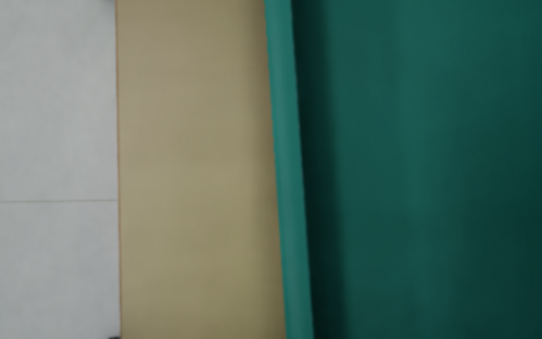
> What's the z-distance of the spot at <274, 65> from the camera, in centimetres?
10.1 cm
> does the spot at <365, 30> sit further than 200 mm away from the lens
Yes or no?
no
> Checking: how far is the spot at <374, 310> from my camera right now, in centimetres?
12.2 cm
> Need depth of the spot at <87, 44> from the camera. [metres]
0.882 m
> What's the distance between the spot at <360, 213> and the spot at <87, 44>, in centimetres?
86.0 cm
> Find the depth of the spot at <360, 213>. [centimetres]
12.2 cm
